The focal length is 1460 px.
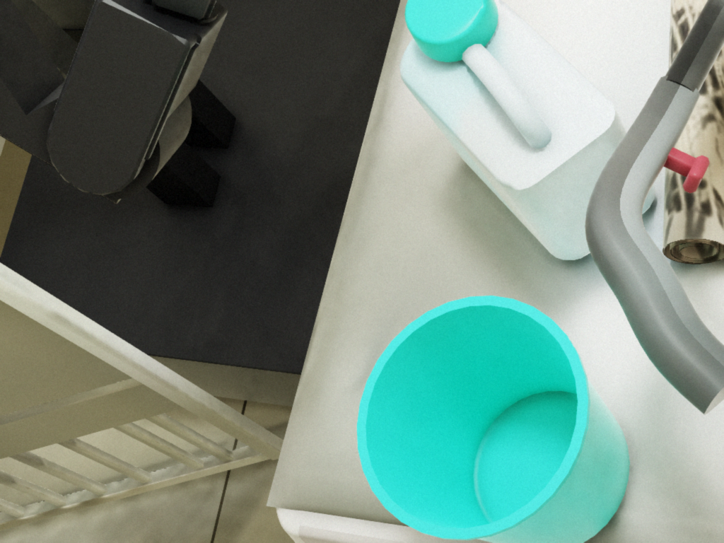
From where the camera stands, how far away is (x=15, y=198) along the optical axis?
2.58 m

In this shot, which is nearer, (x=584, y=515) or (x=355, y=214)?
(x=584, y=515)

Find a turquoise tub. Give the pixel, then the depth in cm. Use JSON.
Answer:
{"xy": [498, 401], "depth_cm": 109.7}

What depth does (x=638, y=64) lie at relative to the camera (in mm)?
1168

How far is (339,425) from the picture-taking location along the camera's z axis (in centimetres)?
117.9

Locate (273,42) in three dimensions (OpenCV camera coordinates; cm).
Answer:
(-13.3, -34.4, 218.7)

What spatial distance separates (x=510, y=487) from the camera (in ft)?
3.56

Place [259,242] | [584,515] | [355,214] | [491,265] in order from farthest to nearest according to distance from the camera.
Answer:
[259,242] → [355,214] → [491,265] → [584,515]

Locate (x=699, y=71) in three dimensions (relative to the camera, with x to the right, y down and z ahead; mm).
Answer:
(223, -132, 963)

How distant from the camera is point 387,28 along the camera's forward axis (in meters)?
2.12

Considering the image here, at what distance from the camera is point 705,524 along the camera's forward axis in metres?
1.01

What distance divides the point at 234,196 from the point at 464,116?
3.653ft

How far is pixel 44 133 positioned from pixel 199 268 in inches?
35.20

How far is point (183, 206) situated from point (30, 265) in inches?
10.28

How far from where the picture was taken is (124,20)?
1.12 m

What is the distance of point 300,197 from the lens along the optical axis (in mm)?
2073

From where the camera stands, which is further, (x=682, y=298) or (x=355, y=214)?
(x=355, y=214)

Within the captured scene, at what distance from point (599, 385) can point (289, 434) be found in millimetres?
278
